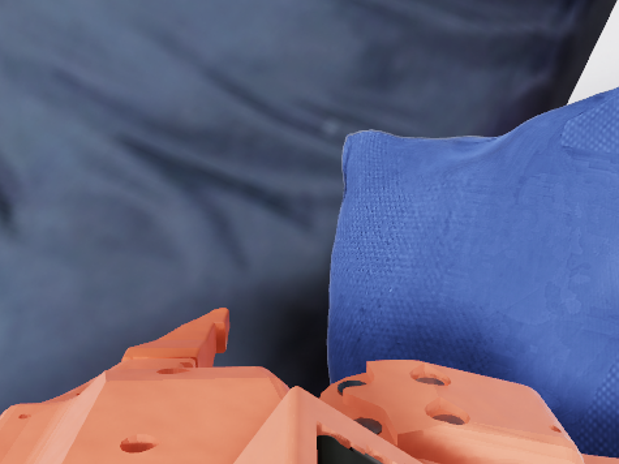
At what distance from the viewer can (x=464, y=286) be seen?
6.94 inches

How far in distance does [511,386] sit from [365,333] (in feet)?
0.26

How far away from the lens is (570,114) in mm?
166

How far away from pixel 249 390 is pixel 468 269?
8.7cm

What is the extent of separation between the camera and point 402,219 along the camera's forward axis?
7.49 inches

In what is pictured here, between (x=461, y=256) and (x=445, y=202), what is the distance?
0.044 ft

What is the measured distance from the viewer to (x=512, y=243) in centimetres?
17.1

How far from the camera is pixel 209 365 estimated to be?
0.17m

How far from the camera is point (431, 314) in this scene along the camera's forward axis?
0.588 feet

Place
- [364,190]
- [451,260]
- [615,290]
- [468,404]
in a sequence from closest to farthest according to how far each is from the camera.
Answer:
[468,404] < [615,290] < [451,260] < [364,190]

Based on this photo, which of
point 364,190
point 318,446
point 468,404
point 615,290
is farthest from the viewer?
point 364,190

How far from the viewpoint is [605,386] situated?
0.506 ft

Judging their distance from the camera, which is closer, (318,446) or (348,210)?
(318,446)

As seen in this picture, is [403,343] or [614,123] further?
[403,343]

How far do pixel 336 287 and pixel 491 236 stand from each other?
0.138 feet

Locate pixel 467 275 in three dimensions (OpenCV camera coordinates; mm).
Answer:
(35, 10, 176)

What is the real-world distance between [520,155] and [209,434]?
0.11 metres

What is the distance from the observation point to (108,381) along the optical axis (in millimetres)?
105

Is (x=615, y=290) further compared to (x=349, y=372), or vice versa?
(x=349, y=372)

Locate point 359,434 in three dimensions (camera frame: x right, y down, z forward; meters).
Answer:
(0.004, 0.018, 0.073)

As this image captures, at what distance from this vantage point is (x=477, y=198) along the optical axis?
0.18m

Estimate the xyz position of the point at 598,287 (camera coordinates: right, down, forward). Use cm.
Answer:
(5.7, 1.1, 16.0)

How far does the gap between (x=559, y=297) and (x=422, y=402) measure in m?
0.08
